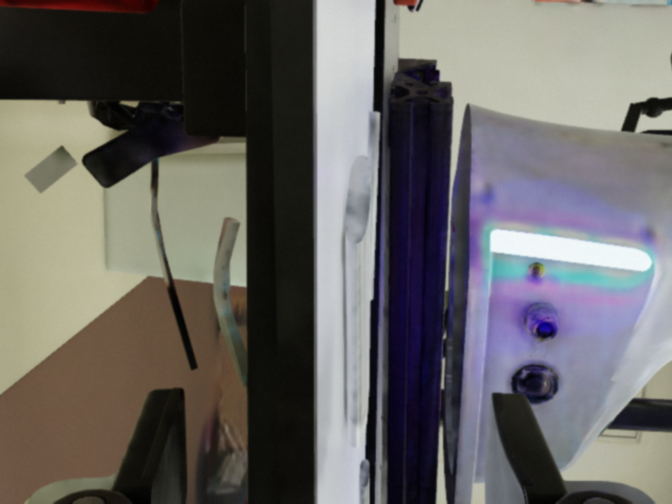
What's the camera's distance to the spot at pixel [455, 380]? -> 549 millimeters
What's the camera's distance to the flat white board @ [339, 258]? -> 185 millimeters
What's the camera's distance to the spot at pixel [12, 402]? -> 1856 millimeters
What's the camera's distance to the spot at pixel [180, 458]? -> 160 millimeters
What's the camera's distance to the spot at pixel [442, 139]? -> 382 millimeters
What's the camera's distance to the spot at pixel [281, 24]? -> 123 millimeters
